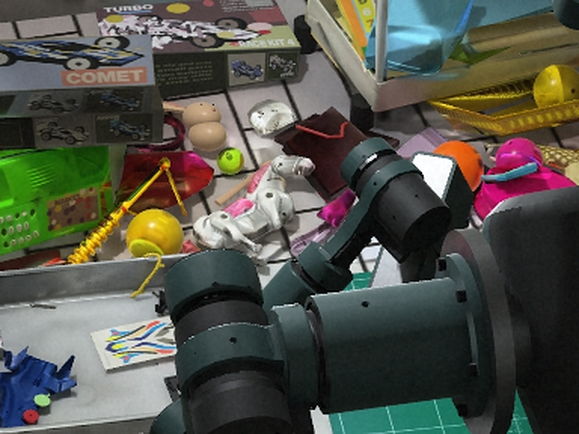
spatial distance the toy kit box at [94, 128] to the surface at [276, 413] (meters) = 0.9
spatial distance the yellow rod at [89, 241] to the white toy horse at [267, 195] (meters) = 0.2
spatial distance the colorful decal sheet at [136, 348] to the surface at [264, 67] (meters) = 0.5
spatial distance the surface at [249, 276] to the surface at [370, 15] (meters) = 1.1
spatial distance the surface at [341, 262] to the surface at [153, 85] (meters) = 0.6
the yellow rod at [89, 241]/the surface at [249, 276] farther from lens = yellow rod at [89, 241]
